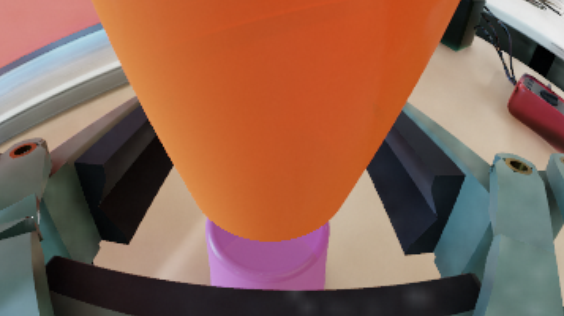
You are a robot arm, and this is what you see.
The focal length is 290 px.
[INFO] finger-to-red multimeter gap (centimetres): 39
